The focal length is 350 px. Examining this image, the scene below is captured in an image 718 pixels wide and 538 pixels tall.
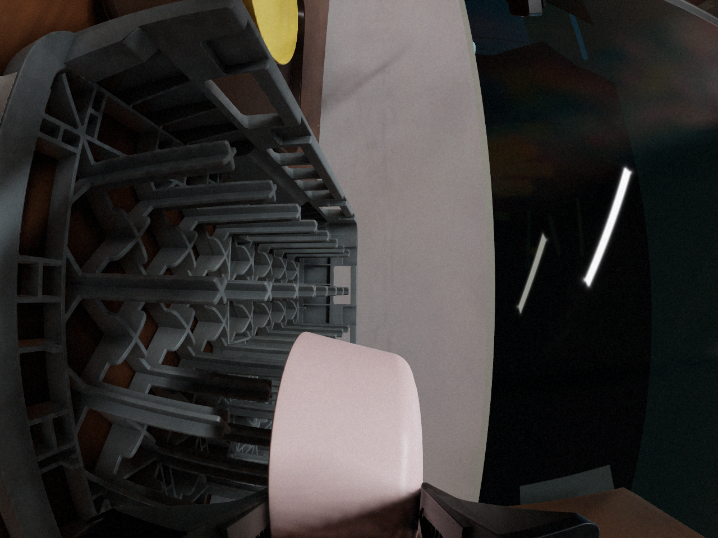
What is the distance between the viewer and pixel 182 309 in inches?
8.69

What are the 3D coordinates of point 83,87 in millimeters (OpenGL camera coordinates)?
(-135, 89, -119)

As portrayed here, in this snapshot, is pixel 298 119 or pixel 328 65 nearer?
pixel 298 119

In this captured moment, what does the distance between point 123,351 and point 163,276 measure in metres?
0.063

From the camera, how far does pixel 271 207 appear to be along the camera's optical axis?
230 mm

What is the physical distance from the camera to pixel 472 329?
663 mm

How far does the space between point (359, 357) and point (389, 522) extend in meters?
0.062

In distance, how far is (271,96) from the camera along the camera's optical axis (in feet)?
0.555

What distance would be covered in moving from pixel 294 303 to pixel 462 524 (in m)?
0.434

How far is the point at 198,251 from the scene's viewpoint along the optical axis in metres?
0.270

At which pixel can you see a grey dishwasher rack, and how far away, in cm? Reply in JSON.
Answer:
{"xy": [127, 55], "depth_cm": 10.8}

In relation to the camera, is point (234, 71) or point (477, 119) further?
point (477, 119)

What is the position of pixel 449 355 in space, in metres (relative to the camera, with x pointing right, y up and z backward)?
(0.178, -0.169, -0.664)

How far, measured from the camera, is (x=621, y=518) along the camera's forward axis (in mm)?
450

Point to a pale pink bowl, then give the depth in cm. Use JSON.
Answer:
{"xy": [314, 464], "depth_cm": 9.4}

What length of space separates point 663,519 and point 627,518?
8.4cm

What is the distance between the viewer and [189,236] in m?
0.220

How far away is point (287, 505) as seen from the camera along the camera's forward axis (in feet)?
0.286

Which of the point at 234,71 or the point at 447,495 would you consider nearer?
the point at 447,495
